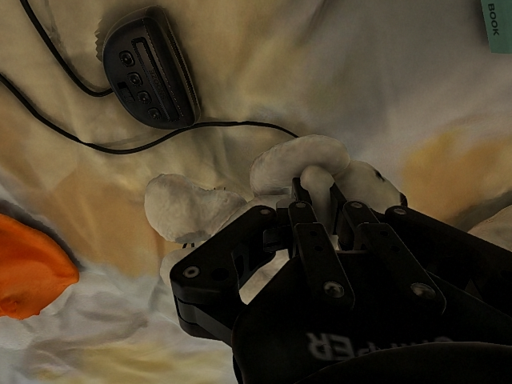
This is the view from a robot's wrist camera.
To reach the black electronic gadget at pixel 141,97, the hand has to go left.
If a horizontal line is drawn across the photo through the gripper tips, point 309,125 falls above it.
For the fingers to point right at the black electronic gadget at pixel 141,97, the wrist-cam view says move up.
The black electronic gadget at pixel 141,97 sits 22.0 centimetres from the camera.
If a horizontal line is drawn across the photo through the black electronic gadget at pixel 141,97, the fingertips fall below it.
